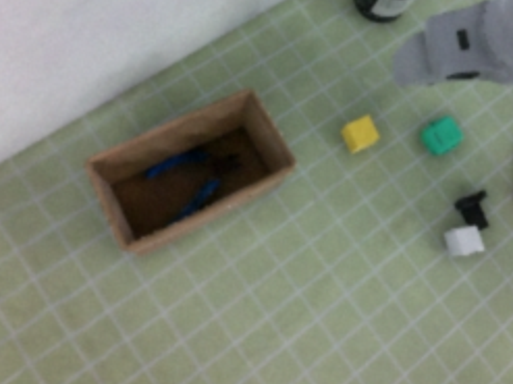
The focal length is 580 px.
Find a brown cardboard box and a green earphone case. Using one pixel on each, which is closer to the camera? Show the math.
Brown cardboard box: pixel (133, 227), depth ~ 69.6 cm
Green earphone case: pixel (435, 133), depth ~ 79.6 cm
Comparison: 69.6 < 79.6
Answer: brown cardboard box
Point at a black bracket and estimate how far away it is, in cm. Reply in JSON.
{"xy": [470, 202], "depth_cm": 78.2}
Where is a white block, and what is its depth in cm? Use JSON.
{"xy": [468, 237], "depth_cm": 74.8}
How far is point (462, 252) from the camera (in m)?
0.740
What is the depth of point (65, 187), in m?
0.700
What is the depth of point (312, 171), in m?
0.767
